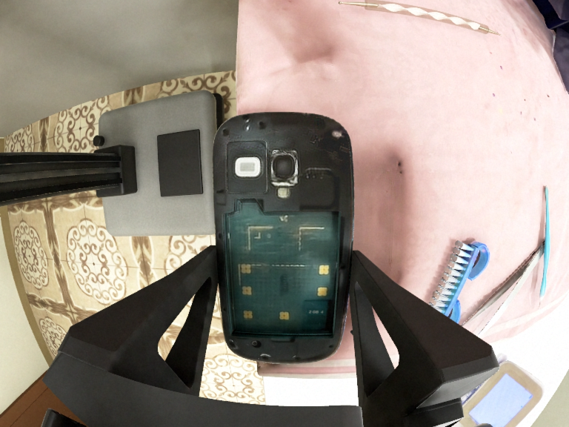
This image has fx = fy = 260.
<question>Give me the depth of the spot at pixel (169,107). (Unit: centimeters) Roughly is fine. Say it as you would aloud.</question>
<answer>Seventy-two centimetres</answer>
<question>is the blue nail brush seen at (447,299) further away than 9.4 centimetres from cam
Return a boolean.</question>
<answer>True</answer>
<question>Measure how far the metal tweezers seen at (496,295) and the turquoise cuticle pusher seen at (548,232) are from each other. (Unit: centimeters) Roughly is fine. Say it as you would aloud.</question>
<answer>Seven centimetres</answer>
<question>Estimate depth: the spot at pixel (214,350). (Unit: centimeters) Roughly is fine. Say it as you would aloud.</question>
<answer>One hundred nine centimetres</answer>
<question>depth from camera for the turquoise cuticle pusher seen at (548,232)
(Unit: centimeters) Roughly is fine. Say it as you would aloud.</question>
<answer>Thirteen centimetres</answer>
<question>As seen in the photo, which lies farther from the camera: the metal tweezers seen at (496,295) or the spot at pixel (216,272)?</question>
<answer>The metal tweezers seen at (496,295)</answer>
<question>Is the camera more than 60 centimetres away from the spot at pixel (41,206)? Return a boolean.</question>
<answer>True</answer>
